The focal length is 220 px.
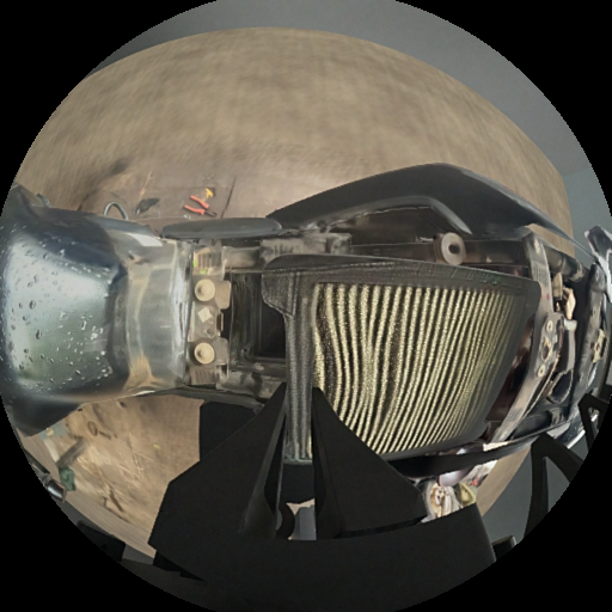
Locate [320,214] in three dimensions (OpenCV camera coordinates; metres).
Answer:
(0.018, -0.107, 0.242)

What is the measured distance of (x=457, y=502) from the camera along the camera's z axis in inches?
33.80

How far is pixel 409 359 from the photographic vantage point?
0.09 metres

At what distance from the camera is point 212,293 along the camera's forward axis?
234 millimetres

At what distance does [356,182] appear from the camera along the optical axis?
0.780ft

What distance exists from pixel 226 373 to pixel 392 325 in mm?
210

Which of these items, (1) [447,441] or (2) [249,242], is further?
(2) [249,242]

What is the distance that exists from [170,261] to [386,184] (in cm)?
26.9

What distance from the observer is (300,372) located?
0.307 feet

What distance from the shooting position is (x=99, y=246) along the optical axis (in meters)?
0.15

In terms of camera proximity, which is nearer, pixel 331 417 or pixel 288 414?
pixel 331 417

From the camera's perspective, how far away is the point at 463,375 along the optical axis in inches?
3.70

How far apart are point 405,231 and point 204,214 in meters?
1.02

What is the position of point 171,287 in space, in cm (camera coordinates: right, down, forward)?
(-14.7, -2.0, 20.9)

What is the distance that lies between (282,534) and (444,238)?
1.48 meters

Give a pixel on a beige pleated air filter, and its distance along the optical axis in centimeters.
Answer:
[446,356], 9.0 centimeters

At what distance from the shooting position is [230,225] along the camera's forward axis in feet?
0.94

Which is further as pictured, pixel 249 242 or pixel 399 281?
pixel 249 242
